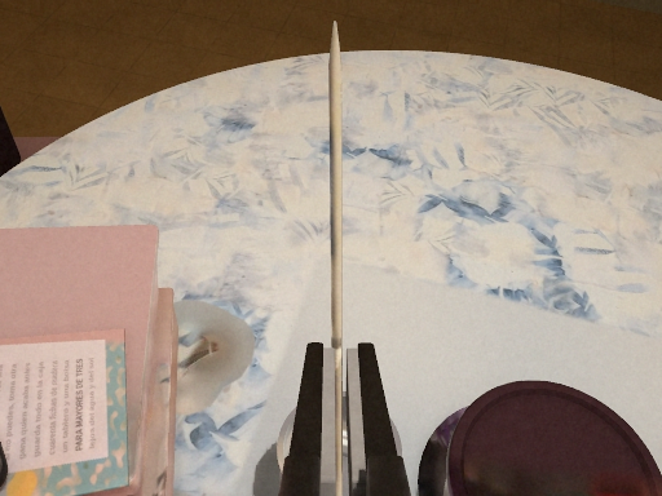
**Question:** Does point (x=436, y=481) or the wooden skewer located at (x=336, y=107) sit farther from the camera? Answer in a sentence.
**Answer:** Measured from the camera, the farther of point (x=436, y=481) and the wooden skewer located at (x=336, y=107) is point (x=436, y=481).

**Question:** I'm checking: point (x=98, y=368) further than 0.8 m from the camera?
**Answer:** No

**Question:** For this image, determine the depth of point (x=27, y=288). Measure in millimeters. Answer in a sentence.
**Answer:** From where the picture was taken, point (x=27, y=288) is about 457 mm away.

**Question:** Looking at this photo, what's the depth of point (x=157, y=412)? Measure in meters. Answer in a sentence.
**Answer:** In camera coordinates, point (x=157, y=412) has a depth of 0.472 m.

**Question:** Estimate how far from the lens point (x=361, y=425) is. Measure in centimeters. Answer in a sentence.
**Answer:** The distance between the lens and point (x=361, y=425) is 14.3 cm.

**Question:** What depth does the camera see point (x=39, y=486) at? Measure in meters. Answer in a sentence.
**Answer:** From the viewpoint of this photo, point (x=39, y=486) is 0.368 m away.

